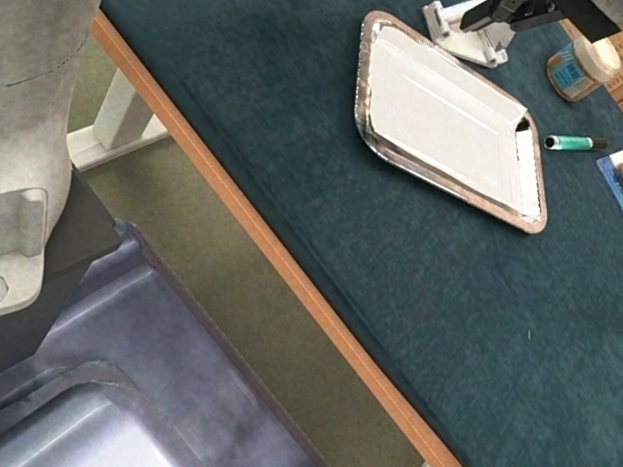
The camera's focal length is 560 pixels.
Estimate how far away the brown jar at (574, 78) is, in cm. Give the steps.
Actual span ≈ 7.1 cm
Edges: (558, 52), (585, 95)
Span in the image = √((585 - 558)² + (95 - 52)²) = 51 px
Depth = focal length × actual span / span in the image = 560 × 7.1 / 51 = 78.0 cm
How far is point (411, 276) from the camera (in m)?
0.48
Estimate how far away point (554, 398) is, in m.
0.54
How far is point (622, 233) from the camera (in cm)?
75.9
